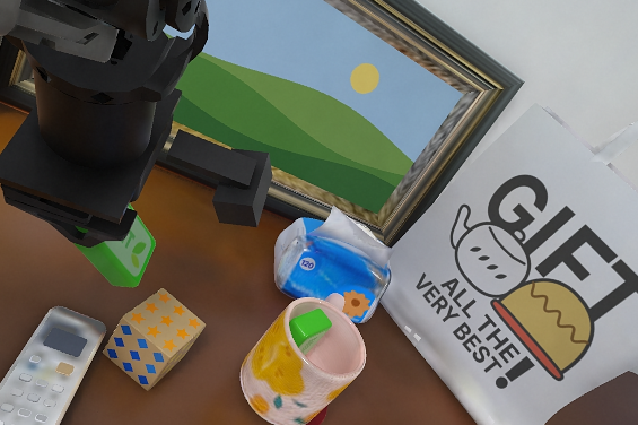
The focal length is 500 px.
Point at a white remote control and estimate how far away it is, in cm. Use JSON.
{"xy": [66, 347], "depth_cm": 41.1}
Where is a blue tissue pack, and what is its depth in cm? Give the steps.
Pixel: (340, 257)
Endpoints: (279, 235), (387, 289)
Size in pixels = √((387 − 279)² + (289 − 235)²) = 121 px
True size ≈ 16.2 cm
Depth = focal length × true size / size in pixels = 500 × 16.2 / 121 = 66.9 cm
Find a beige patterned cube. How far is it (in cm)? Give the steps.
Pixel: (160, 343)
Endpoints: (124, 370), (181, 303)
Size in pixels = √((181 − 124)² + (370 − 303)²) = 88 px
True size ≈ 7.5 cm
Depth = focal length × true size / size in pixels = 500 × 7.5 / 88 = 42.6 cm
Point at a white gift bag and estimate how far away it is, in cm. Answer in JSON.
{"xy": [564, 237], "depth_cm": 60.5}
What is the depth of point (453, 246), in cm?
68.6
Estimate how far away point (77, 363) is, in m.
0.41
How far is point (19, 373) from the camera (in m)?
0.38
